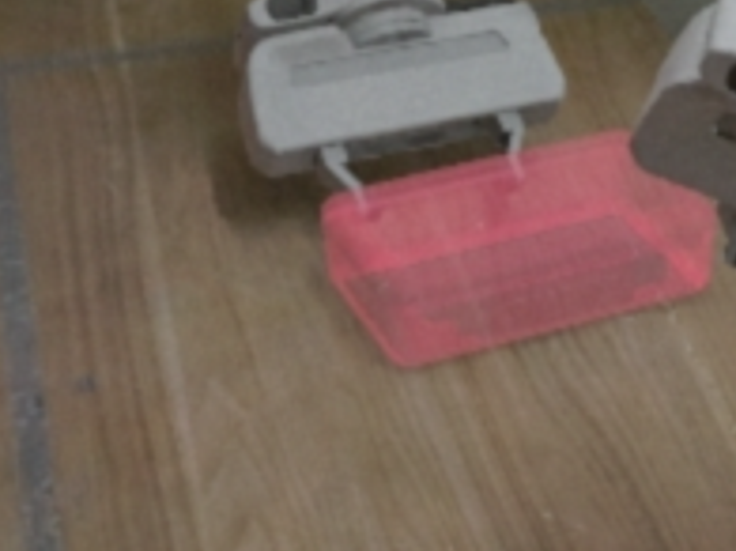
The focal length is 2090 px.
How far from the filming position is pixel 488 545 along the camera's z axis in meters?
1.020

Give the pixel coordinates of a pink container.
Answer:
(560,220)

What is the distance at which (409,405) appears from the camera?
1.124 meters

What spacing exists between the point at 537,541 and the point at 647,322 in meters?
0.207

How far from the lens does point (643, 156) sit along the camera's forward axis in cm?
84.1

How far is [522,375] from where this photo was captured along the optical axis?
3.751ft

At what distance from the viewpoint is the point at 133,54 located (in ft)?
4.979

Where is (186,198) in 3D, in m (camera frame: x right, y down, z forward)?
(-0.114, -0.049, 1.331)

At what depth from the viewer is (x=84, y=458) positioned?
1.097 metres

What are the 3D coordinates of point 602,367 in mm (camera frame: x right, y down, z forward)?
(129, 51, 1146)

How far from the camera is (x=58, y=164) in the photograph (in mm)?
1378

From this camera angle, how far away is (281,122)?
1.235 meters
